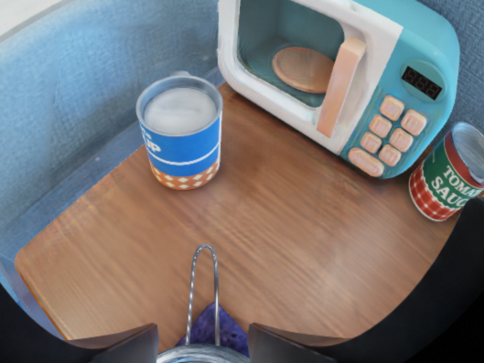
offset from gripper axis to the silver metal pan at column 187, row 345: 0.9 cm to the left / 5.6 cm down.
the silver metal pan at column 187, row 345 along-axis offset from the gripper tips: 3.6 cm.
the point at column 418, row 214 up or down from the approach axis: Down.
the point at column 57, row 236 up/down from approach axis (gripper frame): 3.7 cm down.
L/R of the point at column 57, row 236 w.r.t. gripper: Left.
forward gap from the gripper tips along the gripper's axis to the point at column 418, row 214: 13.6 cm.
